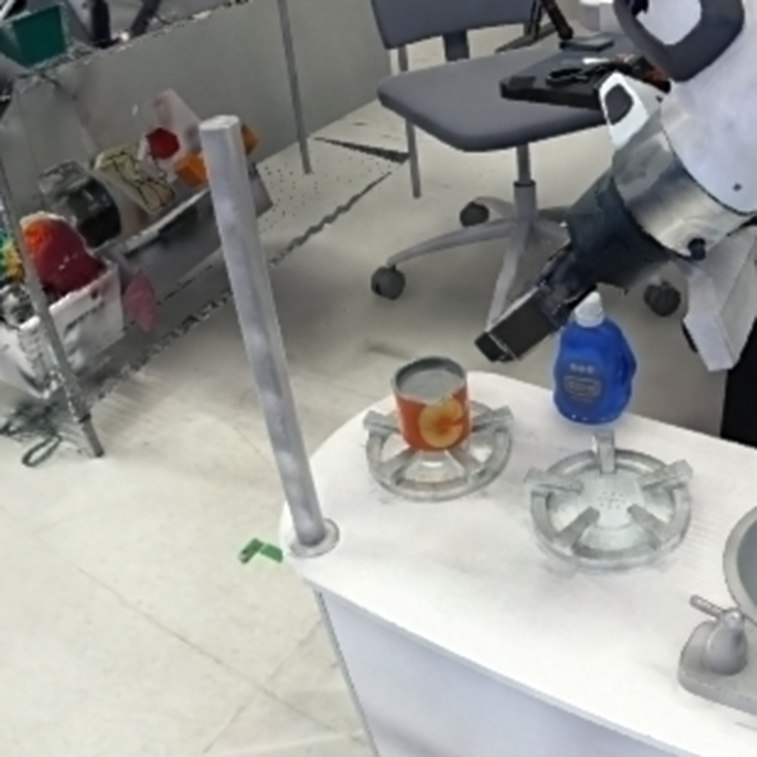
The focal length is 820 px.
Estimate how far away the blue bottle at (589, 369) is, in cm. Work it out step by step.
Actual size ≈ 7.4 cm
Endpoints: (553, 369), (636, 369)
Size in pixels = 636 - 553 = 83 px
Distance = focal length × actual size / size in pixels = 820 × 7.4 / 83 = 73.1 cm
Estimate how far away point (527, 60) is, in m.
1.746
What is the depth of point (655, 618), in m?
0.557
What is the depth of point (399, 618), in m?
0.576
